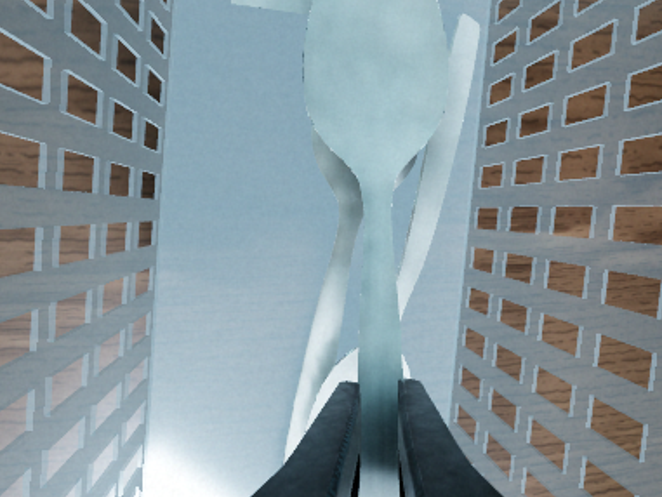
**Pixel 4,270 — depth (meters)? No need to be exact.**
about 0.13 m

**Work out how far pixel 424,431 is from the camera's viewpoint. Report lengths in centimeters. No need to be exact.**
about 7 cm

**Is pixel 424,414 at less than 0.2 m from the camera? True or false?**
true

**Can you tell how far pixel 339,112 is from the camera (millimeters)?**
about 112 mm

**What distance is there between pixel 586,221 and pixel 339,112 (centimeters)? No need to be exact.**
about 10 cm

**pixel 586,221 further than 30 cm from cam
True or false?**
false

